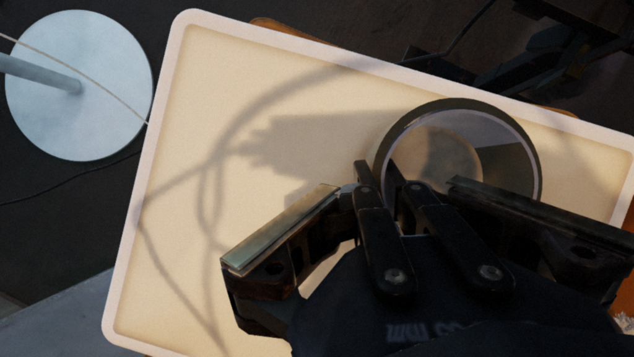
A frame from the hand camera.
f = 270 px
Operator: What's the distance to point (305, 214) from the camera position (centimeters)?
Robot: 10.5 centimeters
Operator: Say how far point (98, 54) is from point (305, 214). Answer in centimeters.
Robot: 137.9 centimeters
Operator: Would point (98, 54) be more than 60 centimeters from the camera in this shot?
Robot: yes
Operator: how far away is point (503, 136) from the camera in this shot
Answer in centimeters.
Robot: 15.3 centimeters
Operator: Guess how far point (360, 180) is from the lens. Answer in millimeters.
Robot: 143 millimeters
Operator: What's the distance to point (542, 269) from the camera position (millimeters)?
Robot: 93 millimeters
